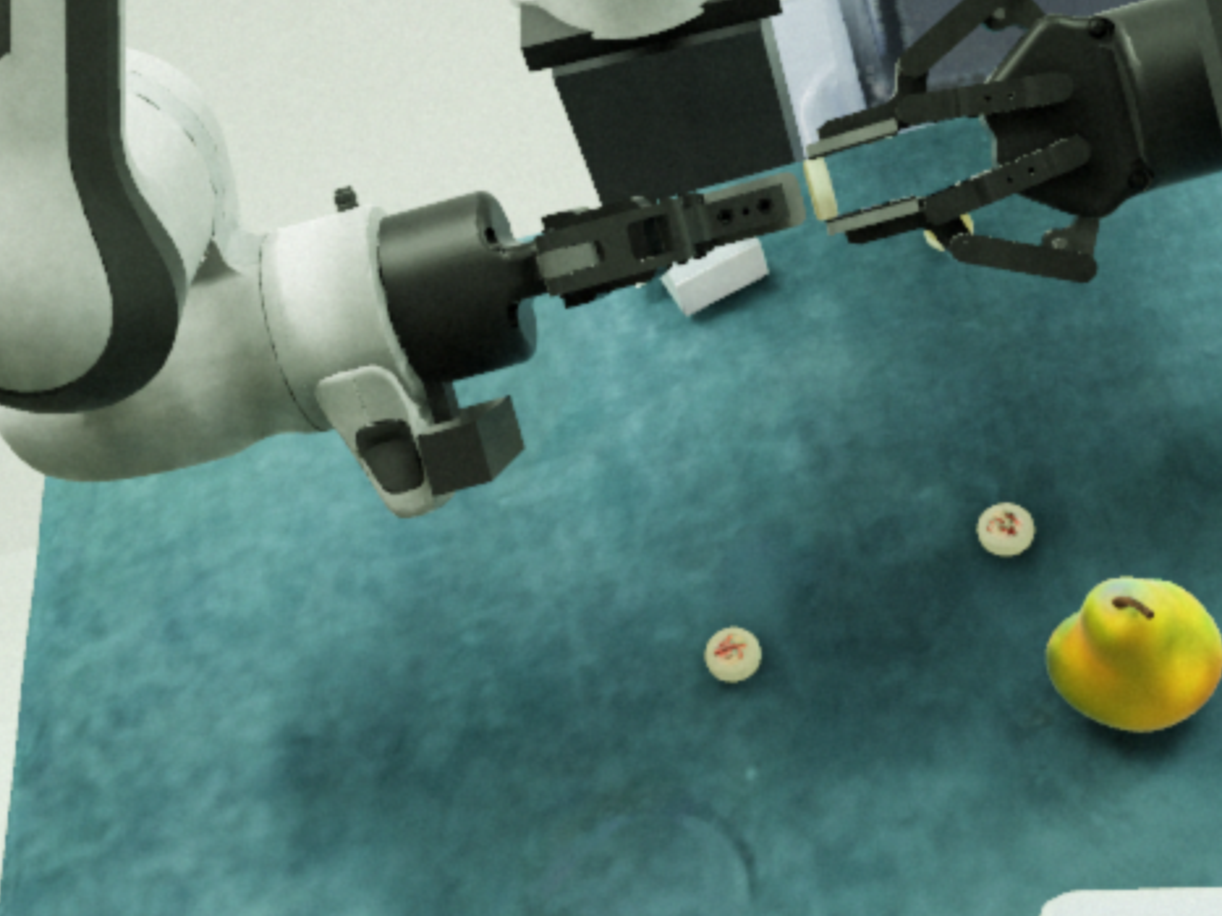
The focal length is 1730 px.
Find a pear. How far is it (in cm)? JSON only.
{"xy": [1144, 639], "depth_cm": 69.8}
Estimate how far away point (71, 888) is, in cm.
84.3
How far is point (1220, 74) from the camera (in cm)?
62.8
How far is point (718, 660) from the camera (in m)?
0.820
